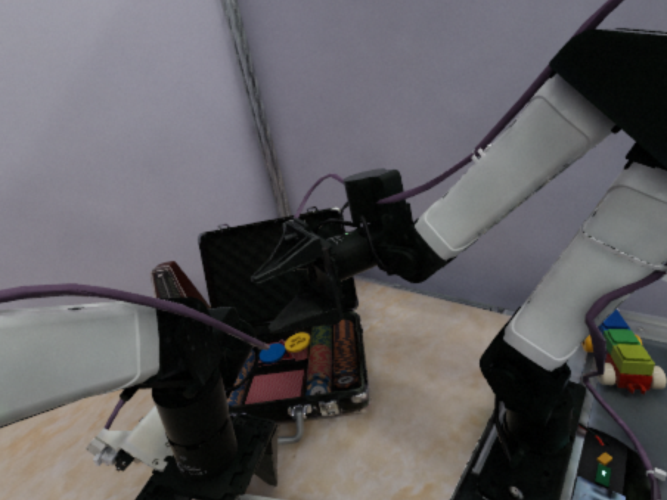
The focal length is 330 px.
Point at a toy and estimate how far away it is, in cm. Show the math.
Location: (632, 360)
Opposite edges: (632, 374), (633, 345)
Apparent size = √((633 - 632)² + (374 - 345)²) = 29 px
Physical size ≈ 3.7 cm
Depth = focal length · physical size / apparent size = 330 · 3.7 / 29 = 42.1 cm
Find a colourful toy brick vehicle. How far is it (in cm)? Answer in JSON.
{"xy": [617, 376], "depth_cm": 43.1}
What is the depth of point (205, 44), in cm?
81.2
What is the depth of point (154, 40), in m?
0.732
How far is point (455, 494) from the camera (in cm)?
37.5
